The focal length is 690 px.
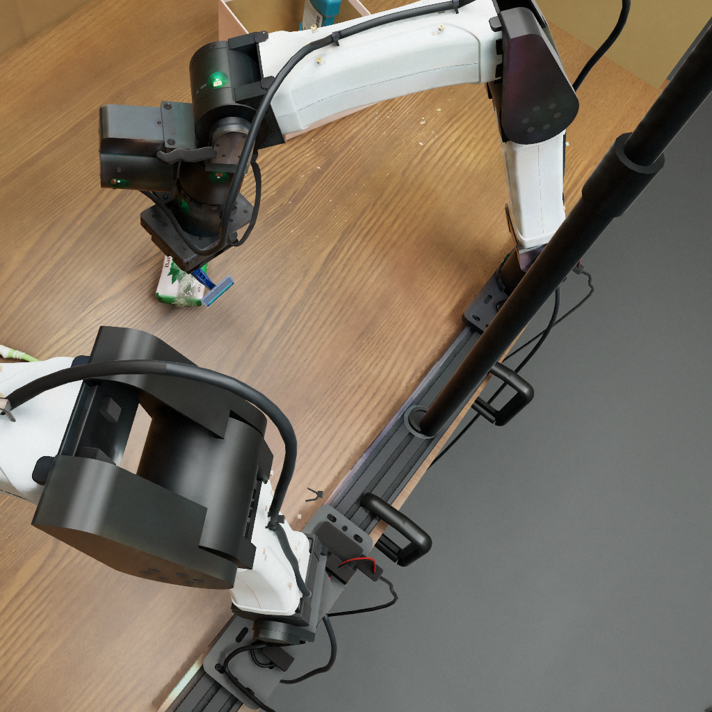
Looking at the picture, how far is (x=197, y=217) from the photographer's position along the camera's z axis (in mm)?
646

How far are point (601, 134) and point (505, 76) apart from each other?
67.8cm

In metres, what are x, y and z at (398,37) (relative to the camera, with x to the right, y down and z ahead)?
(0.031, -0.237, 0.513)

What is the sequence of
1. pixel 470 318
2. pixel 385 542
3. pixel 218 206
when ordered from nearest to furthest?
pixel 218 206 < pixel 385 542 < pixel 470 318

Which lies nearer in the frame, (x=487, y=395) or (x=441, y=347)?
(x=441, y=347)

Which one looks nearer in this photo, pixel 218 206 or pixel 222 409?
pixel 222 409

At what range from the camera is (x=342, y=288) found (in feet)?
2.950

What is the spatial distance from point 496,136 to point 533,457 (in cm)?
86.2

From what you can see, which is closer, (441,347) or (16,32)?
(441,347)

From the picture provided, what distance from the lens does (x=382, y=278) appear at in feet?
3.010

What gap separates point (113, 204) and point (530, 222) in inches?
20.69

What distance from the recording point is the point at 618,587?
1.563m

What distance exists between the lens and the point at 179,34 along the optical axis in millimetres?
1045

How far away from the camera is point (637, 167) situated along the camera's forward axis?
38.9cm

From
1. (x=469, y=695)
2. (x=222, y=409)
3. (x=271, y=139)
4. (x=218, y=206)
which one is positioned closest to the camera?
(x=222, y=409)

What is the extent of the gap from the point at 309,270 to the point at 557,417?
40.81 inches

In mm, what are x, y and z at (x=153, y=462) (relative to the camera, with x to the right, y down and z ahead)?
(-102, 53, 344)

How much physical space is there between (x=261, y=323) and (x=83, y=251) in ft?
0.783

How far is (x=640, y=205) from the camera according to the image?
6.921 ft

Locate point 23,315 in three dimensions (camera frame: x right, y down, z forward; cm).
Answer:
(-38.8, -4.7, 80.2)

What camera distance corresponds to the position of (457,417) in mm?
848

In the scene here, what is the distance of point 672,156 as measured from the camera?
7.328 feet

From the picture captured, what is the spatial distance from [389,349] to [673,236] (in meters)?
1.555
